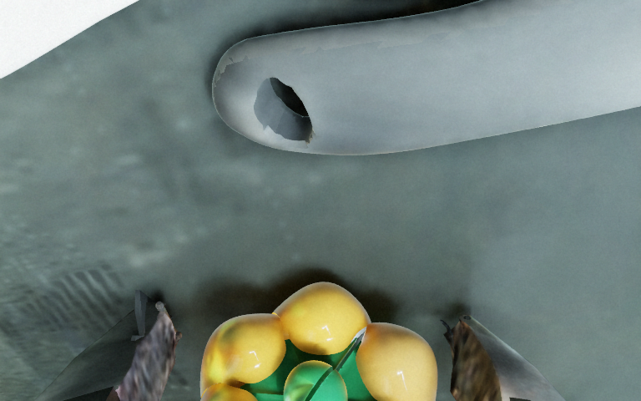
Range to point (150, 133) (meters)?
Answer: 0.111 m
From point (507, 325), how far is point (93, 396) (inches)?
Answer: 3.5 in
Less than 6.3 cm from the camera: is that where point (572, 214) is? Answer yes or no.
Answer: no
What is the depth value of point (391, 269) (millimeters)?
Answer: 134 mm
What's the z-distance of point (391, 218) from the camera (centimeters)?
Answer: 12.4 cm
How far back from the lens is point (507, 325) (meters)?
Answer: 0.147 m
